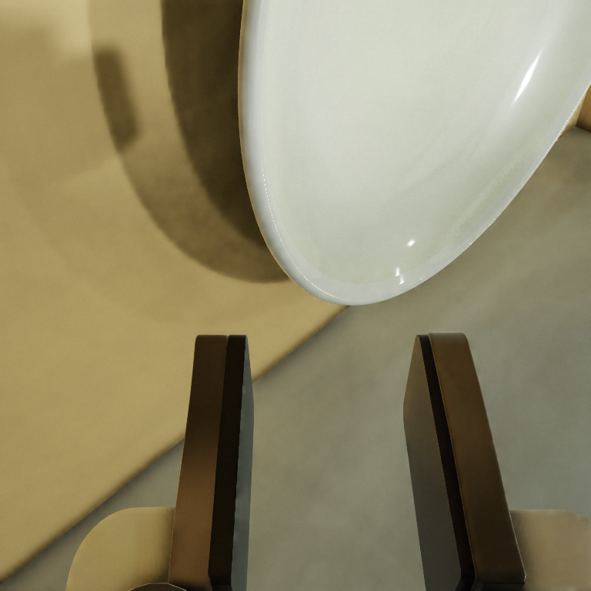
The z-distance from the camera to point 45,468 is 18.8 cm.
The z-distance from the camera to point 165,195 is 16.9 cm.
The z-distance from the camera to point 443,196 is 25.4 cm.
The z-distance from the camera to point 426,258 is 24.8 cm.
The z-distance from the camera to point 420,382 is 9.7 cm.
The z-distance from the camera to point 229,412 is 8.7 cm.
